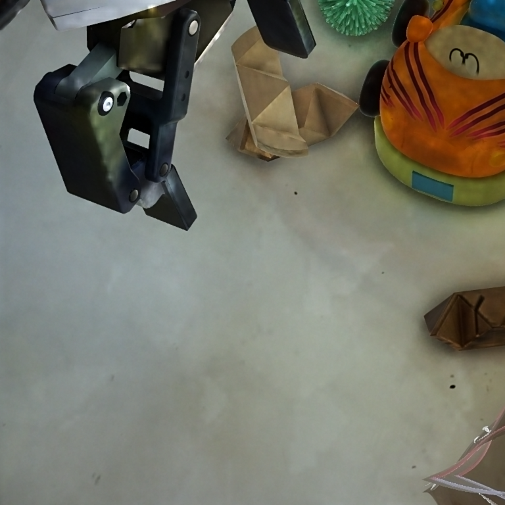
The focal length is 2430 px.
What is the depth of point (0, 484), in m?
1.132
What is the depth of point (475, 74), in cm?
115.9
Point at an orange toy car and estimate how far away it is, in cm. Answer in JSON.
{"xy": [465, 55], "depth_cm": 115.9}
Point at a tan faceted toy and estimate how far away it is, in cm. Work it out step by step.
Pixel: (279, 131)
Edge pixels: (242, 102), (289, 88)
Size in the image = sqrt((289 - 242)**2 + (102 - 88)**2) = 49 px
Real size ~ 2.5 cm
Distance = focal length * real size / size in the image = 2430 * 2.5 / 49 = 124.0 cm
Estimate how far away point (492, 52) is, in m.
1.158
